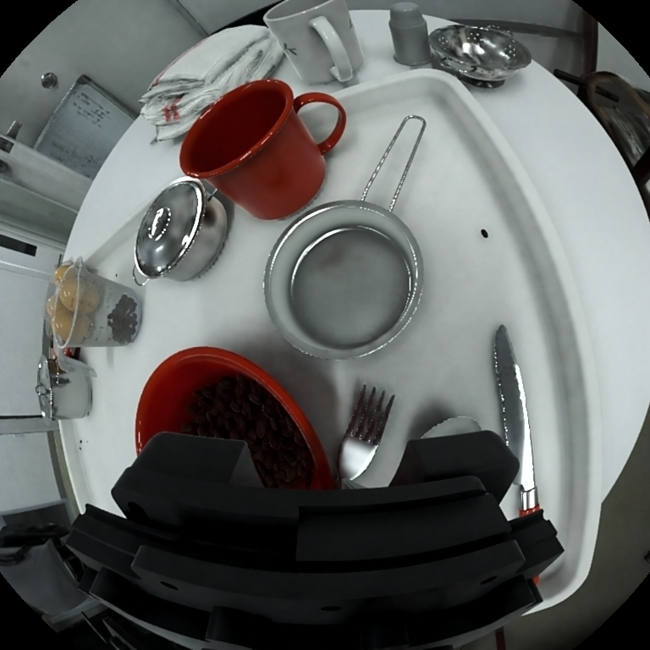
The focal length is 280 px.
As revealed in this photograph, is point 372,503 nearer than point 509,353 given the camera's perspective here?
Yes

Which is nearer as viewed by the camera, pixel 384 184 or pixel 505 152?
pixel 505 152

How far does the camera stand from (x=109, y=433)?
0.273m

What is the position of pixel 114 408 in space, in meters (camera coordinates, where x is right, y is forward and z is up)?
(-0.261, 0.270, -0.103)

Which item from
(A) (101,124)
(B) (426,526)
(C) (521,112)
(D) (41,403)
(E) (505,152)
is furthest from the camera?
(A) (101,124)

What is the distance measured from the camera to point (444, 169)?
17.5 cm

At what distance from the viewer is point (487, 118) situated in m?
0.141

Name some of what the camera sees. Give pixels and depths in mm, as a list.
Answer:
- clear plastic measuring cup (93,318): 199 mm
- red cup (265,162): 147 mm
- white mug (305,24): 148 mm
- white door (64,184): 436 mm
- towel (212,65): 205 mm
- fork (349,453): 172 mm

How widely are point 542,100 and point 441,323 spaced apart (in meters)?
0.258

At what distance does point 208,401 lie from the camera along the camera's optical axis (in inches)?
7.80

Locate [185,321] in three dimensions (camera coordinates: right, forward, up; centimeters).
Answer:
(-12.8, 23.7, 0.4)

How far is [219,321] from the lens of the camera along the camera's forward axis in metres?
0.223

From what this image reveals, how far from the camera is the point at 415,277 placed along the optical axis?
0.149 m

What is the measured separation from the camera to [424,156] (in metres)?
0.181

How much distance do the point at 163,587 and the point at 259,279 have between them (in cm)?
20.8

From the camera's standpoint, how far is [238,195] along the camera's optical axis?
17.4 centimetres

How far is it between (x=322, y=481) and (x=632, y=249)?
281 mm

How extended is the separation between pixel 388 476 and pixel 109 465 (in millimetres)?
365
